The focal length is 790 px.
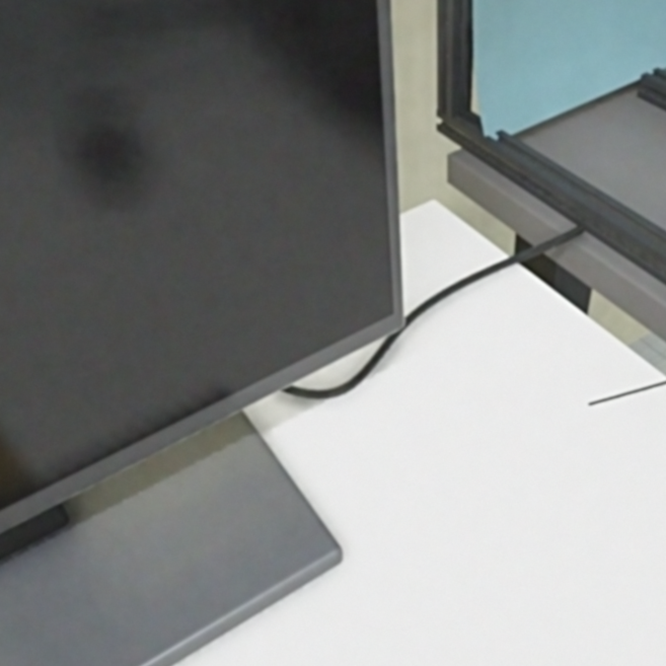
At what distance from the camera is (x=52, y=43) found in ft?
0.75

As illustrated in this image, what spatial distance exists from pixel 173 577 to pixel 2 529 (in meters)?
0.08

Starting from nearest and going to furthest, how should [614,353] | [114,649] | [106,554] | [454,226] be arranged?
[114,649], [106,554], [614,353], [454,226]

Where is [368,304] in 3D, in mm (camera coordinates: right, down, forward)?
(16, -13, 365)

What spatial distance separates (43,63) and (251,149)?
0.08 metres

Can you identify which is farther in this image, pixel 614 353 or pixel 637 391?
pixel 614 353

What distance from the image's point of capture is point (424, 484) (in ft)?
1.29

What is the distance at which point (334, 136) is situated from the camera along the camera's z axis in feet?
0.98

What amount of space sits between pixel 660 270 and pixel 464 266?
11.9cm

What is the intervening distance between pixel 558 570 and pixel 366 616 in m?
0.09

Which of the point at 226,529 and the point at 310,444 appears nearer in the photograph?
the point at 226,529

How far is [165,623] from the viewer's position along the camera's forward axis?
0.34m

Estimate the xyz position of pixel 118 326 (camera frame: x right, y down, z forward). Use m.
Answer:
(-0.080, -0.003, 0.297)

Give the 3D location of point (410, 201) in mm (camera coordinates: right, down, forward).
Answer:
(90, -152, 918)

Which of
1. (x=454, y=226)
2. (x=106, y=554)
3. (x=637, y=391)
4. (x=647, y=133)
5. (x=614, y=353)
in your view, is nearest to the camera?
(x=106, y=554)

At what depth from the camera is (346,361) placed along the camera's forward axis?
0.46m

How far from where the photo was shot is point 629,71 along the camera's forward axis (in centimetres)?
62.9

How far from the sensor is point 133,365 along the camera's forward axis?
312mm

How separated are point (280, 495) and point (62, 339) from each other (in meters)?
0.14

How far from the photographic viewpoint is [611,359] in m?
0.44

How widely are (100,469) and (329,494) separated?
114mm

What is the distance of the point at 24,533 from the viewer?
36.5cm

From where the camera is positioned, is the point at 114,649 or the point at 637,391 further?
the point at 637,391
